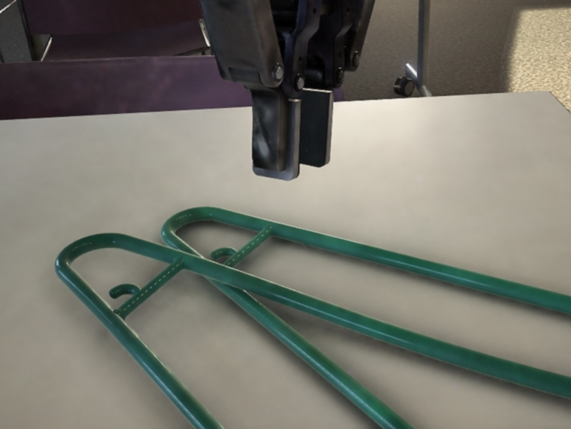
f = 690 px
Pixel column 132, row 222 is how far from the camera, in centimeters? Answer: Approx. 44.3cm
Could you tell me how far apart the green hanger located at column 171, row 391 and pixel column 537, row 369 really are, in centimeters? Answer: Approx. 15.2cm
So how far away from us is pixel column 121, row 94 in this picture, in centimeters? Answer: Approx. 73.5cm
Looking at this photo, what's the depth of pixel column 537, row 369, in centimeters? Answer: Approx. 28.7cm
Estimate the camera's range to pixel column 258, row 259. Use centimeters. Answer: Approx. 39.5cm
depth of the green hanger located at column 171, row 391
Use centimeters. Answer: Approx. 28.3cm
Pixel column 258, row 259 is how far from pixel column 121, row 94, in centimeters? Answer: Approx. 40.3cm
